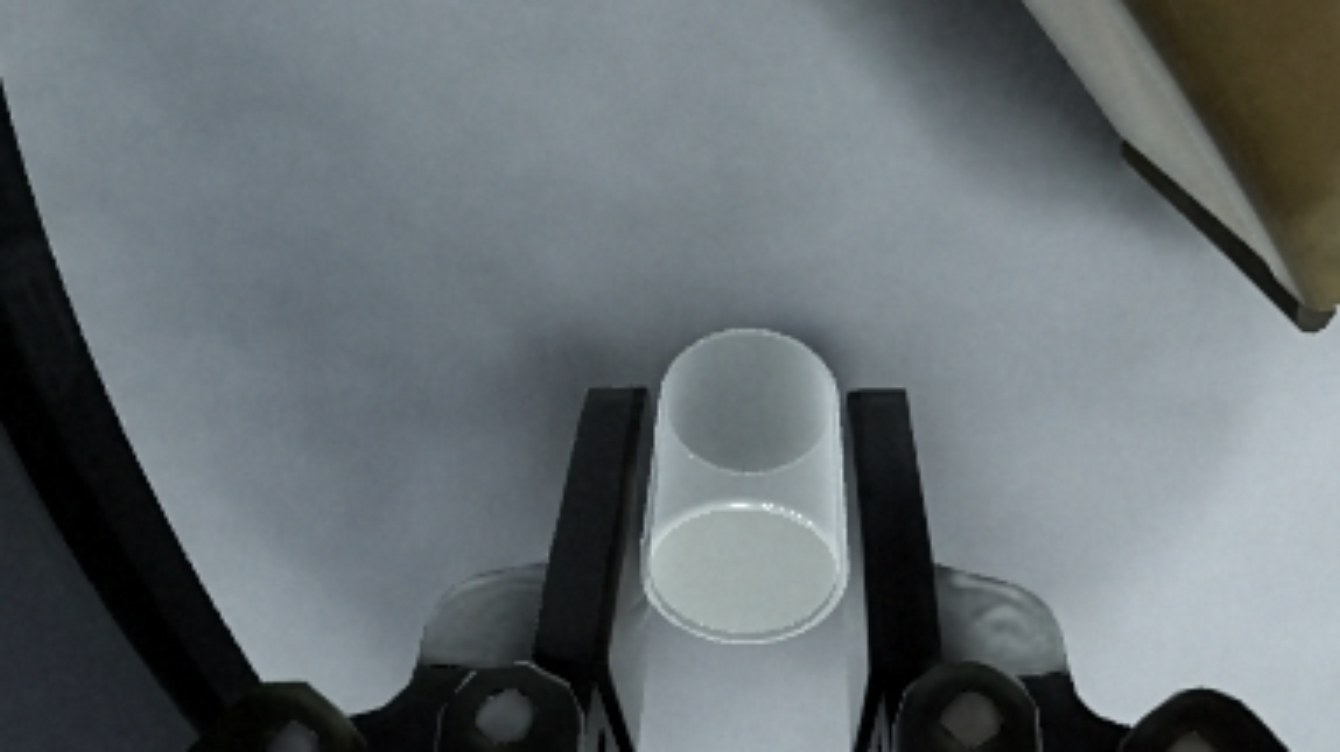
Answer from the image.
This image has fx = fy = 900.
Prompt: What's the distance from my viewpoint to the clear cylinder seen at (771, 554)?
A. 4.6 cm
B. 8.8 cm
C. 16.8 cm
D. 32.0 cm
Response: B

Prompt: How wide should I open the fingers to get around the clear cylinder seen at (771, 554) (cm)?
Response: 2.1 cm.

